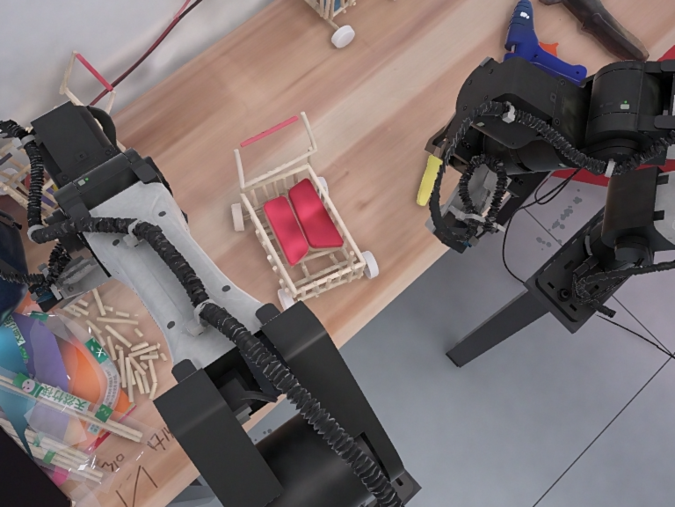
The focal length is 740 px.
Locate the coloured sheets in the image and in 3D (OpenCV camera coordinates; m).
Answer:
[10,356], at (-0.347, 0.108, 0.780)

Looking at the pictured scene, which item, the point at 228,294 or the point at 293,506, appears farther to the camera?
the point at 228,294

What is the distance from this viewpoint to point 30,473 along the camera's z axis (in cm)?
74.2

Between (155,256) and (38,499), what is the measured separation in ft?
1.389

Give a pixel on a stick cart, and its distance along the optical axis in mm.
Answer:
(367, 265), 839 mm

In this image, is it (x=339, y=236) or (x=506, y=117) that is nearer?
(x=506, y=117)

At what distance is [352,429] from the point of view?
38.8cm

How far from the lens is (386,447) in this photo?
39.8 centimetres

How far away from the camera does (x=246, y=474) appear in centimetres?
36.9

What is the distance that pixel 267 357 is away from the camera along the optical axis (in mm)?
348

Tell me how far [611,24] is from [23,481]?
0.888 meters

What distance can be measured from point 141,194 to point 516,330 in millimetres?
845

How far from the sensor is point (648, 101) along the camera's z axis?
0.585 m

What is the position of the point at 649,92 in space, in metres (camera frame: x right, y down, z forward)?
(0.248, -0.128, 0.587)

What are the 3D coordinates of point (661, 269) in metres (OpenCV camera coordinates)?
(0.324, 0.016, 0.738)

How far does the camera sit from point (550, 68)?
0.935m

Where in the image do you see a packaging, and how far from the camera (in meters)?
(47, 429), 0.753 meters

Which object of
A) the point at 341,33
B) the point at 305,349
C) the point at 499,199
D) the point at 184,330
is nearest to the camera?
the point at 305,349

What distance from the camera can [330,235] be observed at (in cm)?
78.7

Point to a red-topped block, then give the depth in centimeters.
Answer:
(313, 210), 79.4 centimeters

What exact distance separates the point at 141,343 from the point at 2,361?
0.469 ft
